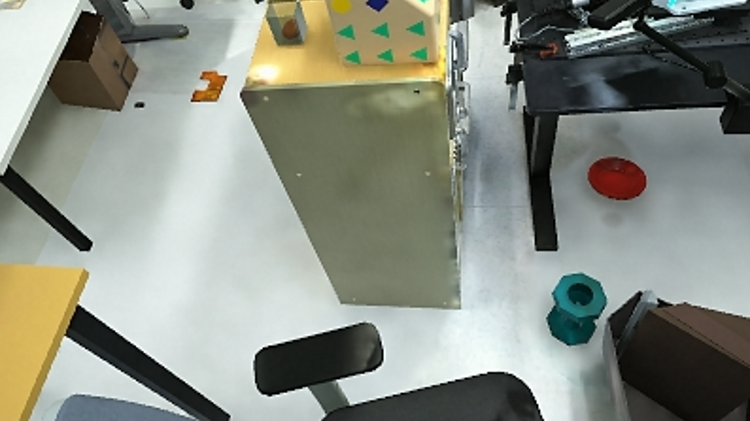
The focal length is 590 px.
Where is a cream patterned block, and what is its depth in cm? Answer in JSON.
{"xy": [361, 8], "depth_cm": 98.5}
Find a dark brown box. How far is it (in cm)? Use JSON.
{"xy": [705, 384], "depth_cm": 132.6}
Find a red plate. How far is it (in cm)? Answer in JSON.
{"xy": [616, 182], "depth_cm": 194.5}
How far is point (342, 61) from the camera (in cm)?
109.5
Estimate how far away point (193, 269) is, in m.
2.113
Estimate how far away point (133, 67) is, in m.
2.800
